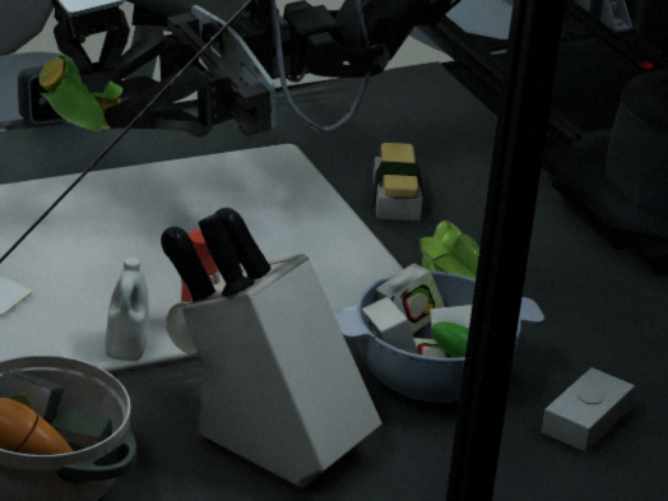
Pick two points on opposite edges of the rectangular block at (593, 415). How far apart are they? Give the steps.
True span ≈ 4.1 cm
Opposite edges: (568, 388), (608, 430)
Apparent span = √((608 - 568)² + (430 - 388)²) = 58 px
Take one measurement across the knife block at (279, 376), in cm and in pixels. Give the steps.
True span ≈ 11.2 cm
Opposite edges: (200, 411), (348, 346)
Apparent span = √((348 - 200)² + (411 - 346)²) = 162 px
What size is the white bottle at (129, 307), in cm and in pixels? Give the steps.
True span ≈ 7.6 cm
Opposite edges: (123, 360), (136, 258)
Apparent span = √((136 - 123)² + (360 - 258)²) = 103 px
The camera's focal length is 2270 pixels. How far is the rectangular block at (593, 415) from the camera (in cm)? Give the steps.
Distance = focal length × true span / apparent span = 2270 × 4.1 / 58 = 160.5 cm
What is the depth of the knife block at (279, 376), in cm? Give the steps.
Distance = focal length × true span / apparent span = 2270 × 11.2 / 162 = 156.9 cm
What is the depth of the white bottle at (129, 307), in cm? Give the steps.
Distance = focal length × true span / apparent span = 2270 × 7.6 / 103 = 167.5 cm
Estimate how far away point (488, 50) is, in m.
2.15
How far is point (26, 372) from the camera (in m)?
1.54
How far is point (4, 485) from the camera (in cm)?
148.1
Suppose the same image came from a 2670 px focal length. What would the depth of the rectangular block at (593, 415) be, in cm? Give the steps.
Distance = focal length × true span / apparent span = 2670 × 4.1 / 58 = 188.7 cm
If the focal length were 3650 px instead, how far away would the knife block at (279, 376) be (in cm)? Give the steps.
Distance = focal length × true span / apparent span = 3650 × 11.2 / 162 = 252.3 cm
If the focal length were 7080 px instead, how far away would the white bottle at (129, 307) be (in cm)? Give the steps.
Distance = focal length × true span / apparent span = 7080 × 7.6 / 103 = 522.4 cm
